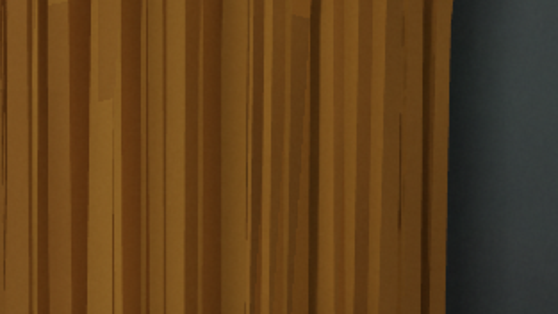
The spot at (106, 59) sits 7.7 cm from the camera.
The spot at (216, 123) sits 7.8 cm from the camera.
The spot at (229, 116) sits 7.8 cm from the camera.
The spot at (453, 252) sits 12.0 cm from the camera.
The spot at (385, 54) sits 8.4 cm from the camera.
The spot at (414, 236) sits 8.6 cm from the camera.
